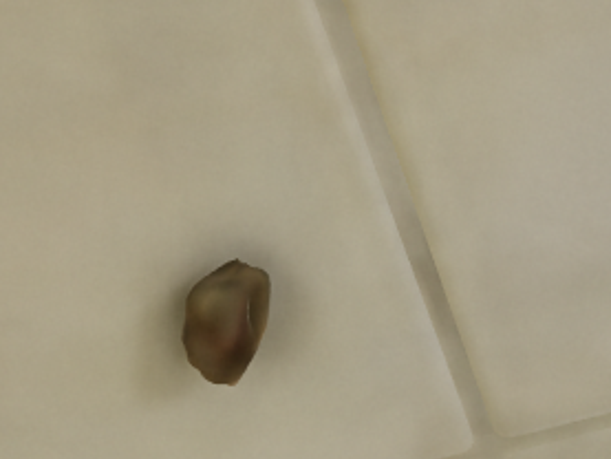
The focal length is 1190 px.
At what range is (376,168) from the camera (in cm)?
12.9

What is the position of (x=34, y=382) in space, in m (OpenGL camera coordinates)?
(-0.033, -0.019, -0.145)

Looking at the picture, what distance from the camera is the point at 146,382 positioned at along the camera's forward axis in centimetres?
14.5

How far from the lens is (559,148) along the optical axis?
0.128 metres

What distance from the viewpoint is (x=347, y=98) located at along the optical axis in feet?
0.406

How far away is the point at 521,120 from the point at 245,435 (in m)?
0.055

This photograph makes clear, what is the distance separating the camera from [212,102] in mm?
123

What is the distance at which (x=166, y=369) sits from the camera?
5.67 inches

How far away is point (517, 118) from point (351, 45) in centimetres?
1.9

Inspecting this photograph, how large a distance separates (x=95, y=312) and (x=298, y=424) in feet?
0.100

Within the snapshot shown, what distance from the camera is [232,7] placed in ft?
0.384

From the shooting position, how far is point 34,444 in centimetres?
15.1

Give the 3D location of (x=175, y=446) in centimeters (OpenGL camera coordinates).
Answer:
(-1.7, -2.8, -15.2)
